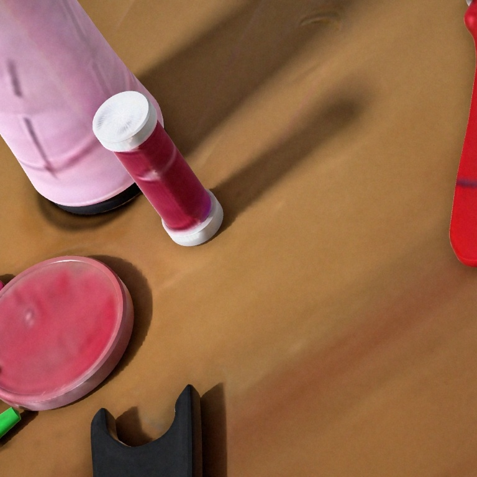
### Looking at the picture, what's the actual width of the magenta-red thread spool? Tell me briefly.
The magenta-red thread spool is approximately 1.7 cm in width.

